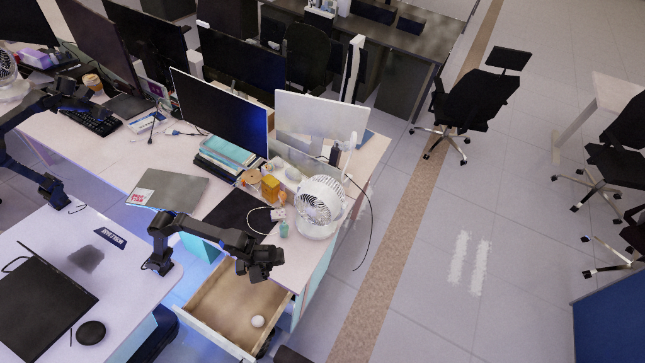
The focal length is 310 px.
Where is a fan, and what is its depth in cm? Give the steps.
Pixel: (318, 224)
Endpoints: (301, 234), (333, 178)
Apparent span = √((333 − 301)² + (234 − 178)²) = 64 px
Physical span ≈ 30.1 cm
Depth = focal length × physical span ÷ apparent span = 310 × 30.1 ÷ 64 = 145.8 cm
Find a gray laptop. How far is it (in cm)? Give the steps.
Pixel: (147, 194)
Endpoints: (135, 185), (201, 196)
Apparent span = √((201 − 135)² + (196 − 185)²) = 67 px
Physical span ≈ 32.3 cm
Depth = focal length × physical span ÷ apparent span = 310 × 32.3 ÷ 67 = 149.4 cm
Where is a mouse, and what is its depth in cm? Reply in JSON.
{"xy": [84, 333], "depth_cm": 106.3}
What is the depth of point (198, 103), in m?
1.46
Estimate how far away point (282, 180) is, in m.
1.51
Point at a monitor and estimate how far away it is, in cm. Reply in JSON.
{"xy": [116, 58], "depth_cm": 154.9}
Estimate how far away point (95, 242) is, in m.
1.31
